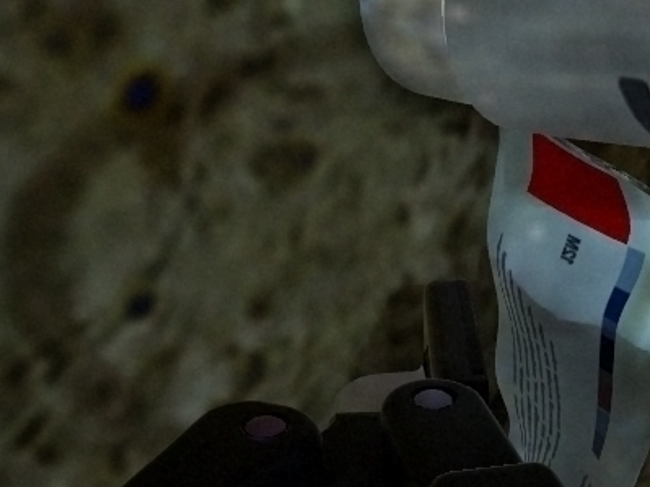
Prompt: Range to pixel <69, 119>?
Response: The camera is separated from pixel <69, 119> by 15.0 centimetres.

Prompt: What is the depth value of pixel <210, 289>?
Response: The distance between the lens and pixel <210, 289> is 17.0 centimetres.

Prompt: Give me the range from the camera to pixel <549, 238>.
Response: Pixel <549, 238> sits 16.8 centimetres from the camera.

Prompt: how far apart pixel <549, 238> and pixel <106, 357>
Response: distance from pixel <549, 238> to pixel <106, 357> is roughly 6.8 centimetres

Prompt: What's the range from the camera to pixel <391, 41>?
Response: The z-distance from the camera to pixel <391, 41> is 17.0 centimetres.

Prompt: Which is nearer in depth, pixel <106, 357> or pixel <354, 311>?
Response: Of pixel <106, 357> and pixel <354, 311>, nearest the camera position is pixel <106, 357>.

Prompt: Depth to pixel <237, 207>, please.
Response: The picture puts pixel <237, 207> at a depth of 16.9 centimetres.

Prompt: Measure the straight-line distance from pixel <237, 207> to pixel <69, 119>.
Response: Straight-line distance, pixel <237, 207> to pixel <69, 119>: 3.0 centimetres.

